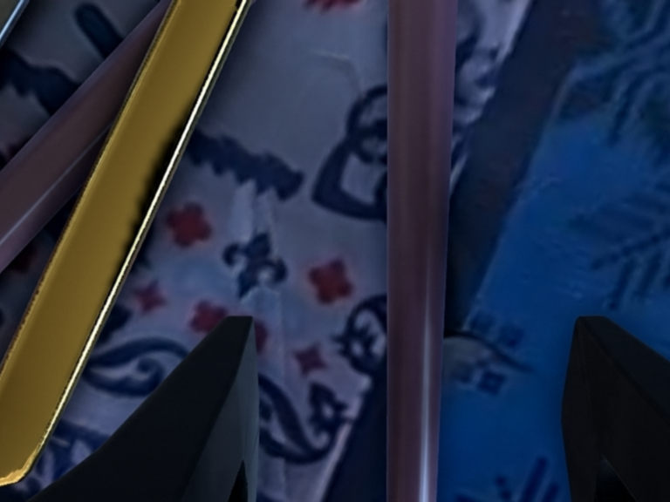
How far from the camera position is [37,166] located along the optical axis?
0.11 m

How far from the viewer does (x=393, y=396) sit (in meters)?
0.10

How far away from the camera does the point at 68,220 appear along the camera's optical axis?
112mm

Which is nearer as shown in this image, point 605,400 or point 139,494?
point 139,494

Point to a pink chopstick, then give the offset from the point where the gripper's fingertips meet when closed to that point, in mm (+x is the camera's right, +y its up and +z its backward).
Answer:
(424, 168), offset (1, 20, 8)

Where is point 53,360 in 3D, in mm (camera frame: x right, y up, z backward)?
(-32, -12, -116)

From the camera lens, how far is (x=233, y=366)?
87mm

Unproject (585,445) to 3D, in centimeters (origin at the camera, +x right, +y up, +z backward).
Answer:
(2.4, -1.9, -9.9)

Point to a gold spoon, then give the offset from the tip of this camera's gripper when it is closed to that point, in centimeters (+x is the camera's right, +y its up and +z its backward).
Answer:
(153, 112), offset (-2.7, 2.6, -0.1)

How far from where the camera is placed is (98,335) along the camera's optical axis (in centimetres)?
11.6

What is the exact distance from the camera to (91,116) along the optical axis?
0.366 feet

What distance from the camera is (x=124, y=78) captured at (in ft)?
0.36

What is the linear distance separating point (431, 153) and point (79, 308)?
4.4 centimetres

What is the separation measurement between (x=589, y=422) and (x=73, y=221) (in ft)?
0.19

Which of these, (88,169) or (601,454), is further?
(88,169)

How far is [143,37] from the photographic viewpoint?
11.1cm

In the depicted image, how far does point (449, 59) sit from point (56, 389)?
58 mm

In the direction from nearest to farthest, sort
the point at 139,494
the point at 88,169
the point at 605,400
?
the point at 139,494 < the point at 605,400 < the point at 88,169

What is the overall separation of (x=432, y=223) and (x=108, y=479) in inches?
1.77
